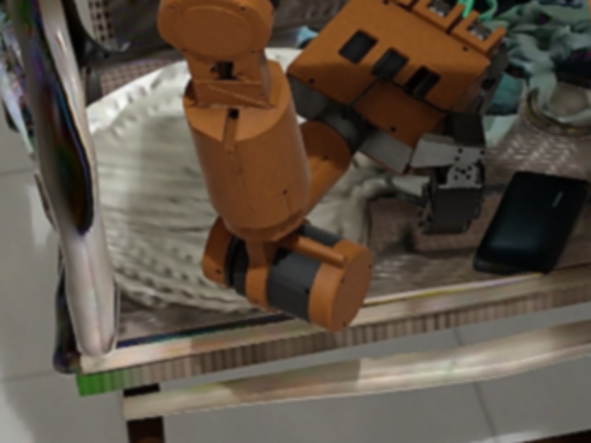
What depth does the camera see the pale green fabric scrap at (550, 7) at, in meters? 2.9 metres
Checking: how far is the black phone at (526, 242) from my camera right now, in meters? 2.7 metres
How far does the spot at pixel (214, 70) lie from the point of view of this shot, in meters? 2.3 metres
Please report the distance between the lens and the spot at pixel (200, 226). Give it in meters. 2.7 metres
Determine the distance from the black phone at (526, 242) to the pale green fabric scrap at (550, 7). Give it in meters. 0.3 metres
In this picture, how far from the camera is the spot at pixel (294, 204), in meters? 2.4 metres
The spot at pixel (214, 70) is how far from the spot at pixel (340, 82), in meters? 0.3 metres
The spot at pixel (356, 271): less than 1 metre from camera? nope
